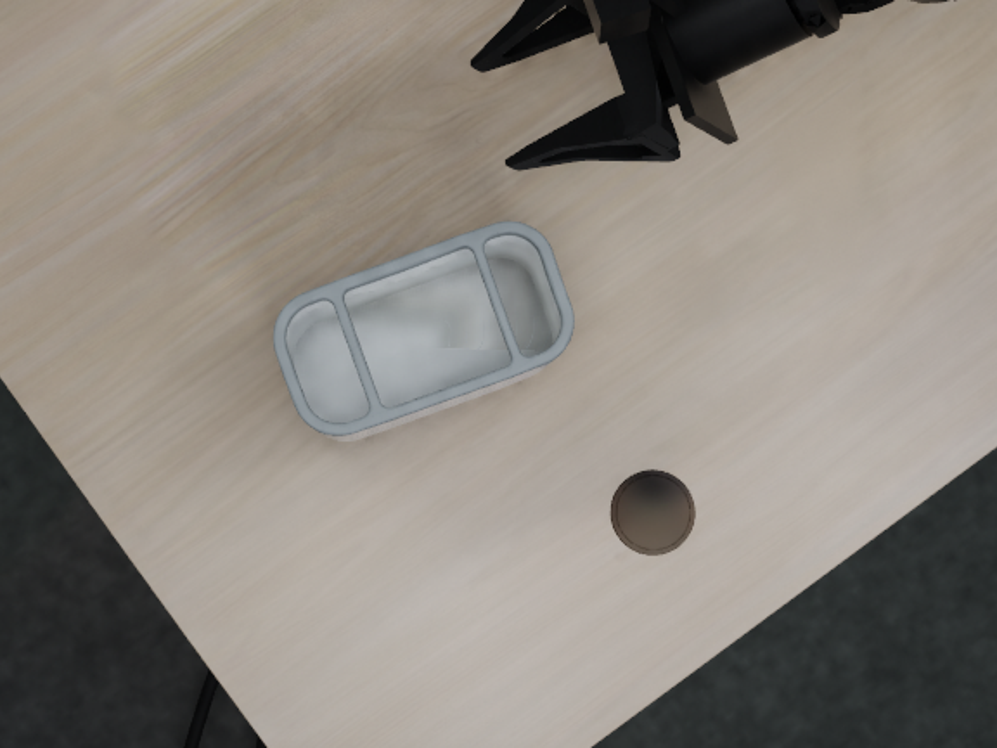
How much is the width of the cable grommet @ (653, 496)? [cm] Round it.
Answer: 5
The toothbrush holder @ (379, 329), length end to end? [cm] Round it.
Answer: 15
